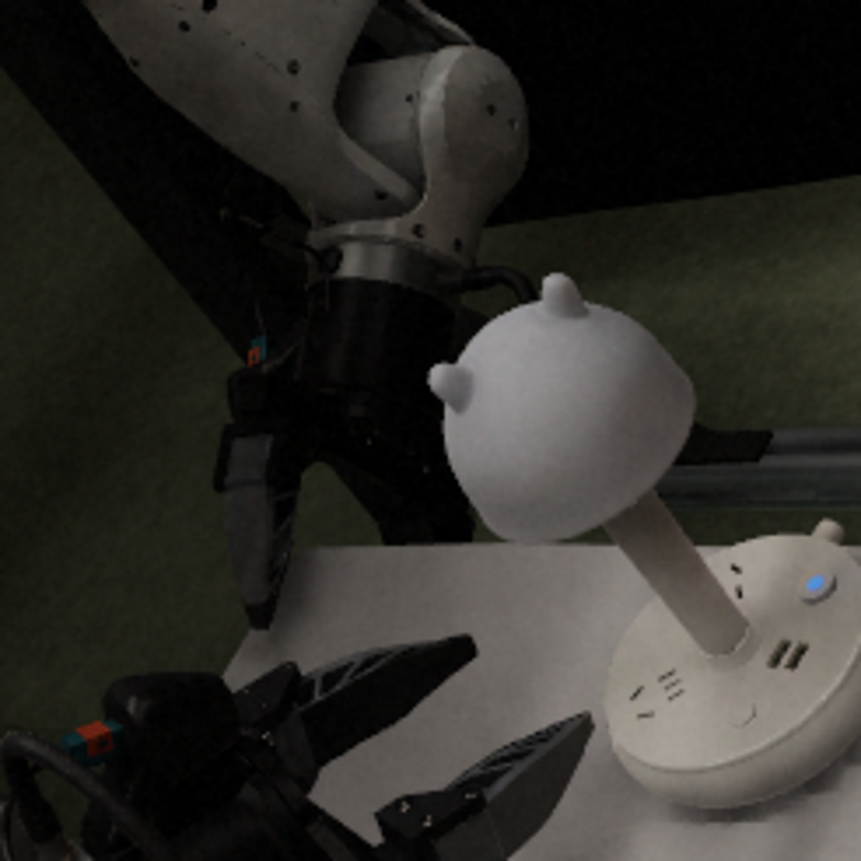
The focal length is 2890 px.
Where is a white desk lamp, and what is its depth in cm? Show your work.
Pixel: (687, 680)
Endpoints: (483, 329), (826, 766)
Apparent size = √((826 − 483)² + (766 − 329)²) = 556 px
Real size ≈ 20.6 cm
Depth = focal length × real size / apparent size = 2890 × 20.6 / 556 = 107.1 cm
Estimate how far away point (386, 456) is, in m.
1.340
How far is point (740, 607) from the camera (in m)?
1.106
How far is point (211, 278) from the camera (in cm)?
220.4
